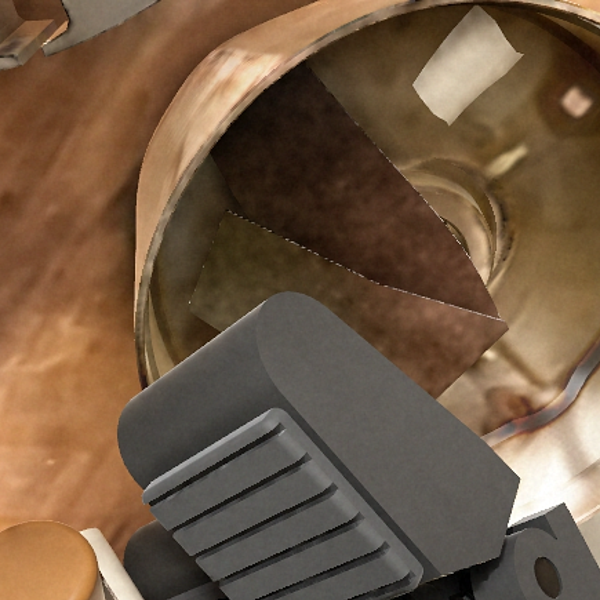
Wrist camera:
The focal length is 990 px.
Depth reading at the off-white scrap located at (450, 82)? [inches] No need to be exact. About 6 inches
